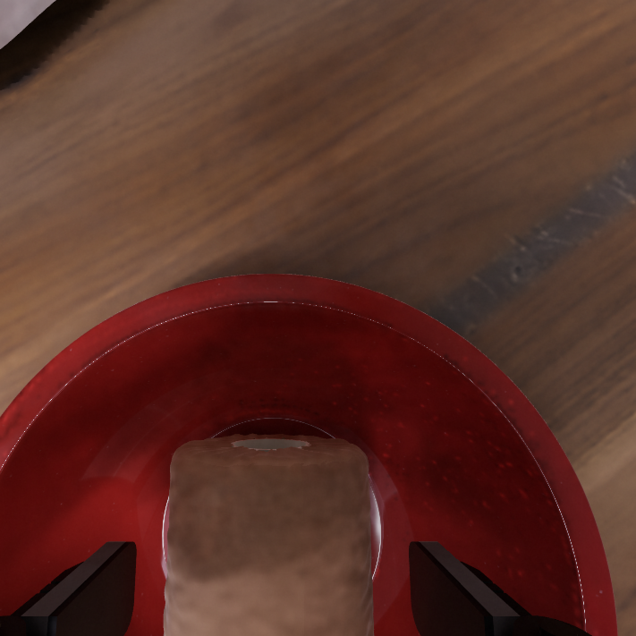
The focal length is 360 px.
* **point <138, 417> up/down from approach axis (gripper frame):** up 4.3 cm
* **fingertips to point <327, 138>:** 17.1 cm
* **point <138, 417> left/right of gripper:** left
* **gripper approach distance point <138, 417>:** 1.7 cm
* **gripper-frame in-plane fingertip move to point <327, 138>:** right 2.4 cm, up 16.5 cm
